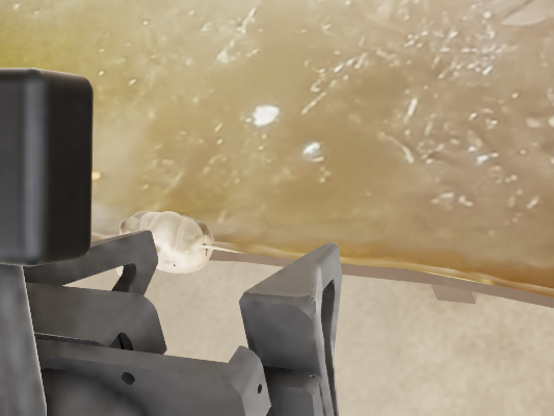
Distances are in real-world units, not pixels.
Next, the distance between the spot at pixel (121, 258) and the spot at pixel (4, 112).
about 13.6 cm

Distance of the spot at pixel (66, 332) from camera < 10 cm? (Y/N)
N

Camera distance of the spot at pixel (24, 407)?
about 21.4 cm

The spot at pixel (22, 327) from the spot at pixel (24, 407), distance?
about 1.9 cm

